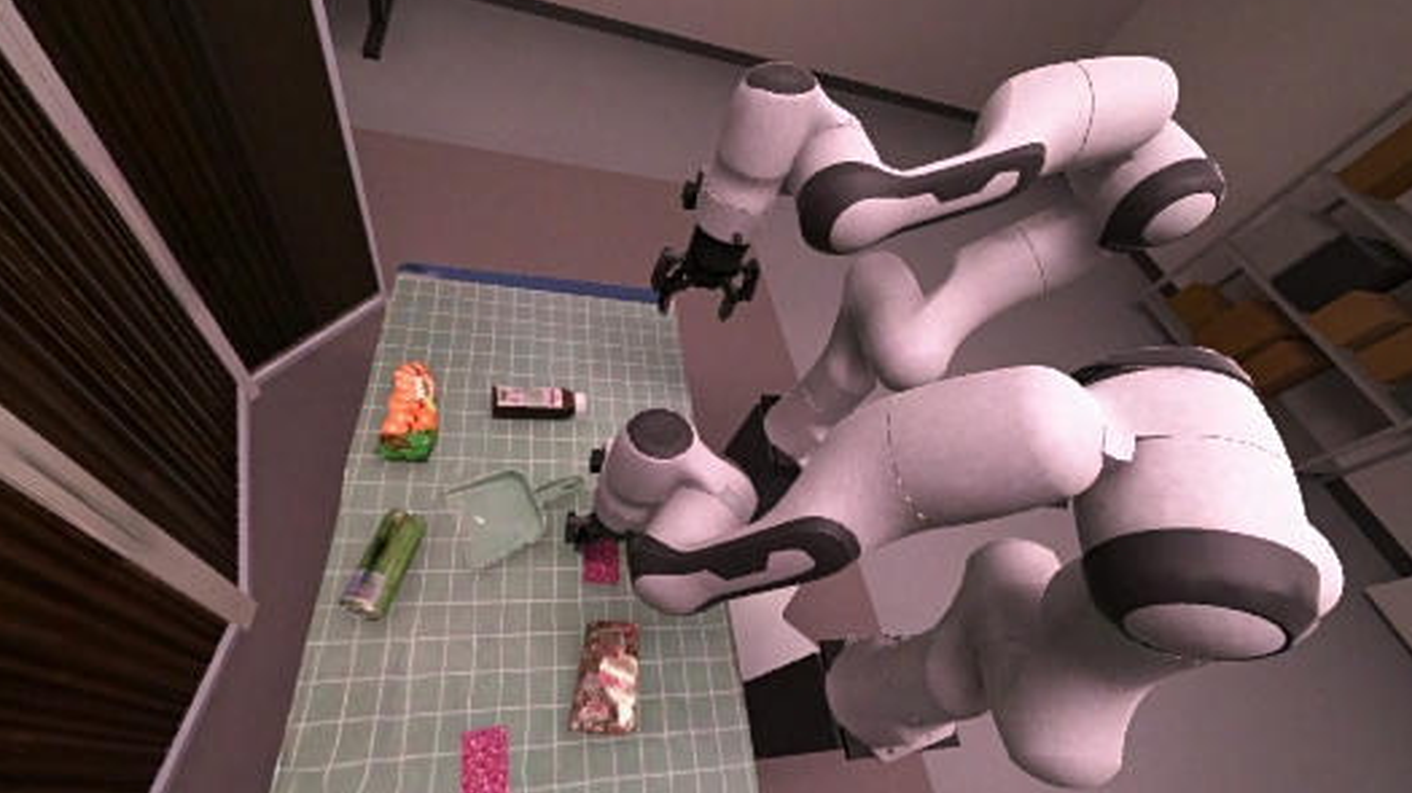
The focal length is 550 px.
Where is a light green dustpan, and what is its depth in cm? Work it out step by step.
Position in the image: (512, 501)
Edge pixels: (457, 530), (583, 485)
Apparent span = sqrt((583 - 457)^2 + (530 - 485)^2) = 134 px
Real span: about 20.5 cm
Depth = focal length * real span / apparent span = 550 * 20.5 / 134 = 84.1 cm
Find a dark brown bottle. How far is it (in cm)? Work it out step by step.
Position in the image: (555, 401)
Edge pixels: (492, 401), (575, 405)
Apparent span = sqrt((575 - 492)^2 + (405 - 401)^2) = 83 px
Real span: about 14.1 cm
Depth = focal length * real span / apparent span = 550 * 14.1 / 83 = 93.4 cm
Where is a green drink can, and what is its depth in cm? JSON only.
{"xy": [404, 528], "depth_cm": 77.4}
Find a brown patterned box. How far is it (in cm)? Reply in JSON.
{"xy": [614, 673], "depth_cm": 76.5}
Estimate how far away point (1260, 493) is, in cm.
30.7
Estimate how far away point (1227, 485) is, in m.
0.311
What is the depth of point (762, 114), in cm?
55.2
